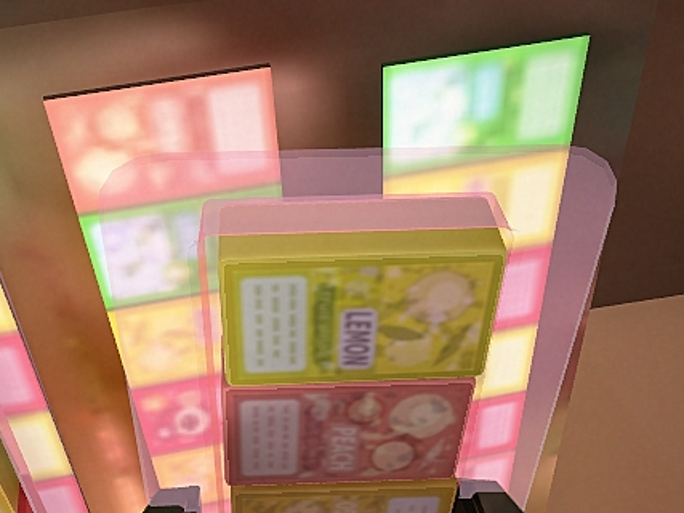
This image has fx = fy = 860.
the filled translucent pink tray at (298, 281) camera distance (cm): 7.5
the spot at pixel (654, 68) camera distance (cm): 19.4
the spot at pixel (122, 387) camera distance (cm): 12.7
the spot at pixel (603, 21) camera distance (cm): 10.2
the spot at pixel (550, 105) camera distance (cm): 10.7
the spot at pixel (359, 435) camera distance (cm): 8.9
